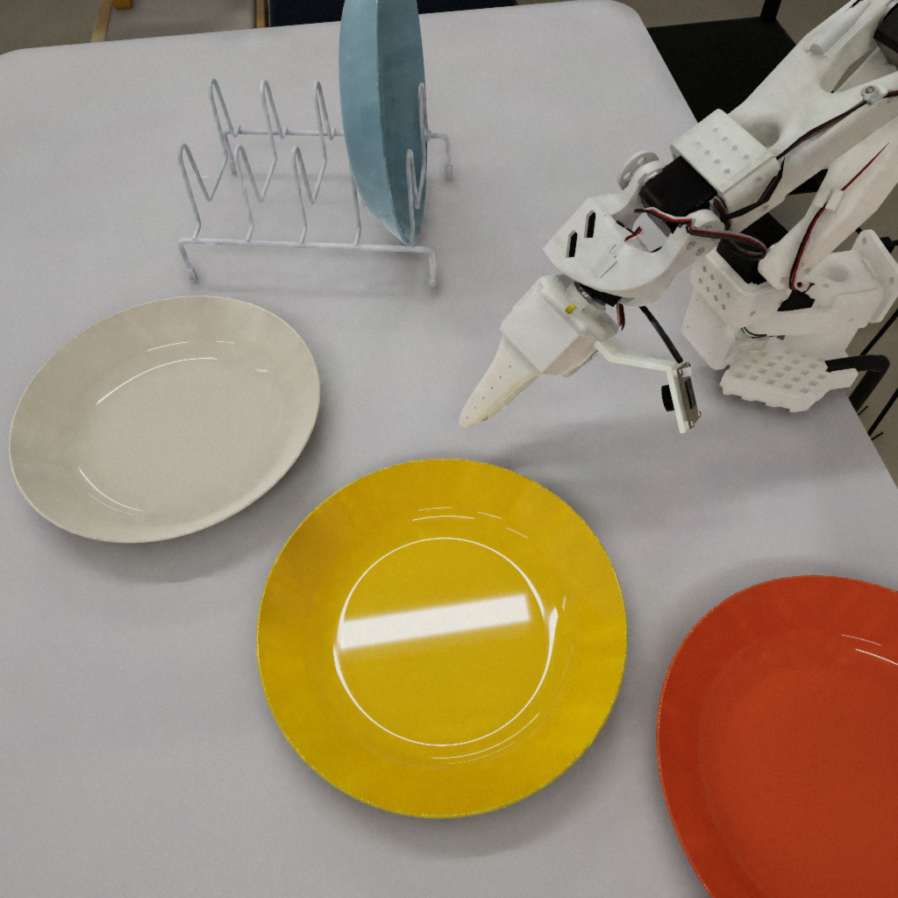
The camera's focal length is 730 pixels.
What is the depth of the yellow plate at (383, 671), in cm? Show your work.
Physical span ≈ 19.9 cm
Opposite edges: (256, 638), (627, 638)
Span in pixels = 627 - 256 = 371 px
Depth = focal length × physical span / span in pixels = 730 × 19.9 / 371 = 39.2 cm
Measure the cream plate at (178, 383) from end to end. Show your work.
Physical span ≈ 20.0 cm
Opposite edges: (15, 479), (314, 359)
Span in pixels = √((314 - 15)² + (479 - 359)²) = 322 px
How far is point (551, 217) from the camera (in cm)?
62.6
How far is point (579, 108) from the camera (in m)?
0.713
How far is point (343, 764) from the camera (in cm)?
36.5
